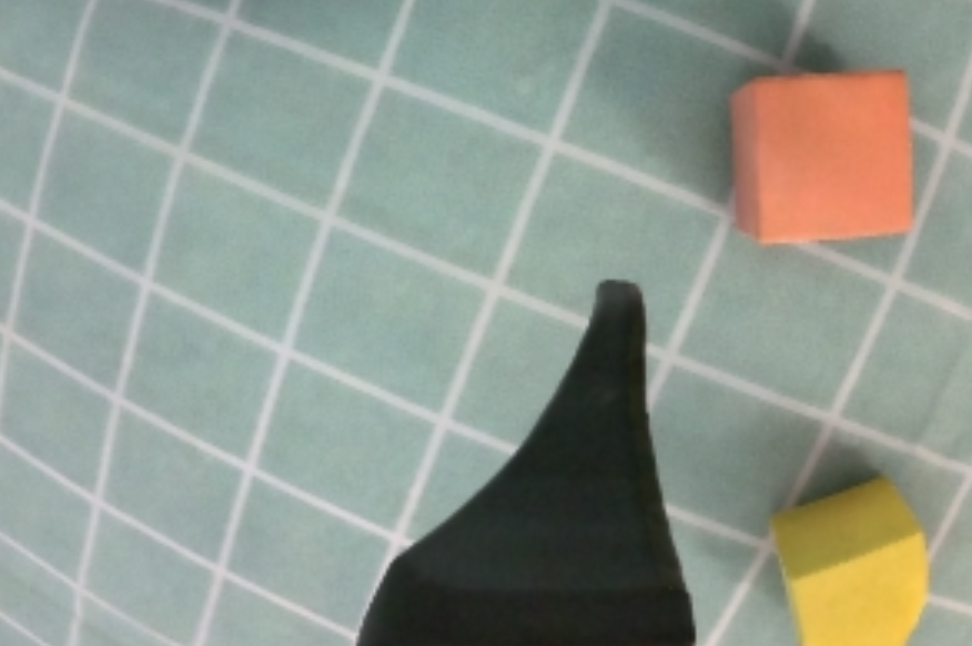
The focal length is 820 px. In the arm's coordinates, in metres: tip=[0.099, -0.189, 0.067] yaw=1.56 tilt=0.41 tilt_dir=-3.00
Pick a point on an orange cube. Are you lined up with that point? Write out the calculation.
Orange cube: at (793, 164)
Spot straight below the gripper: (772, 248)
Error right in the picture ~ -0.001 m
Error up in the picture ~ 0.021 m
Picture right, in the arm's axes = (cos(yaw), sin(yaw)) = (cos(1.56), sin(1.56)) = (0.011, 1.000)
Picture up, in the arm's axes = (-sin(yaw), cos(yaw)) = (-1.000, 0.011)
Move = error right * picture right + error up * picture up = -0.001 * (0.011, 1.000) + 0.021 * (-1.000, 0.011) = (-0.021, -0.001) m
Target = tip + move = (0.099, -0.189) + (-0.021, -0.001) = (0.078, -0.190) m
Distance to move = sqrt((-0.021)**2 + (-0.001)**2) = 0.021 m
Lined up (within 0.02 m)? 0.021 >= 0.02, so no
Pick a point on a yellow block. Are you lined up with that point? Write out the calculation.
Yellow block: at (830, 557)
Spot straight below the gripper: (772, 248)
Error right in the picture ~ 0.012 m
Error up in the picture ~ -0.069 m
Picture right, in the arm's axes = (cos(yaw), sin(yaw)) = (cos(1.56), sin(1.56)) = (0.011, 1.000)
Picture up, in the arm's axes = (-sin(yaw), cos(yaw)) = (-1.000, 0.011)
Move = error right * picture right + error up * picture up = 0.012 * (0.011, 1.000) + (-0.069) * (-1.000, 0.011) = (0.069, 0.011) m
Target = tip + move = (0.099, -0.189) + (0.069, 0.011) = (0.168, -0.178) m
Distance to move = sqrt(0.069**2 + 0.011**2) = 0.070 m
Lined up (within 0.02 m)? 0.070 >= 0.02, so no
